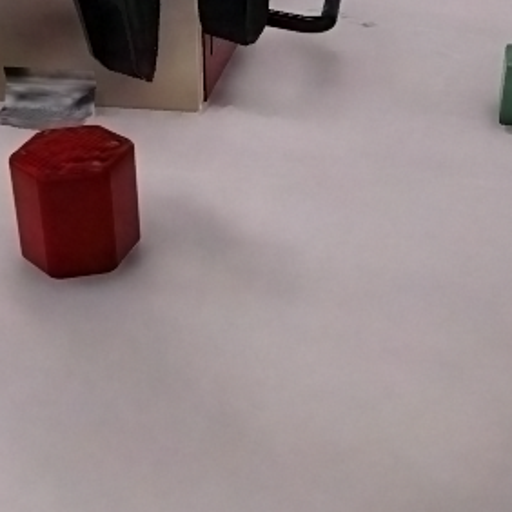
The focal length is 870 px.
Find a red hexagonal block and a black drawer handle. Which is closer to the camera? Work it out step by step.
Red hexagonal block: at (93, 216), depth ~ 29.2 cm
Black drawer handle: at (331, 19), depth ~ 41.9 cm
Depths: 29.2 < 41.9
Closer: red hexagonal block
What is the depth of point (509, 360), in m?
0.256
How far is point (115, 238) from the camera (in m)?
0.300
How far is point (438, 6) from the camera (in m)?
0.571
